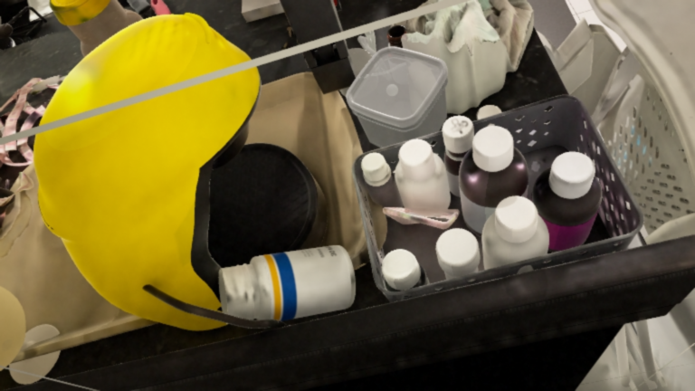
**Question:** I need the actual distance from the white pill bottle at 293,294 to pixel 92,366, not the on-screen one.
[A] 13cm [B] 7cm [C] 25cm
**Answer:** [C]

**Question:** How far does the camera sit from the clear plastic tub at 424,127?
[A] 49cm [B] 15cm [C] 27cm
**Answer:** [A]

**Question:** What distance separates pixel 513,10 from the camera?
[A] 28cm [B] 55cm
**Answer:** [B]

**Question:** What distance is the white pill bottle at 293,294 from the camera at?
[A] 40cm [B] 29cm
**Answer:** [A]

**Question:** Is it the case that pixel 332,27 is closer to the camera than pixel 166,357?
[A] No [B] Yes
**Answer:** [A]

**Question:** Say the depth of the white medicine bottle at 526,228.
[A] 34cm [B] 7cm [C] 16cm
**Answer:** [A]

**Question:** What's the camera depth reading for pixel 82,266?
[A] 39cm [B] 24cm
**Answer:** [A]

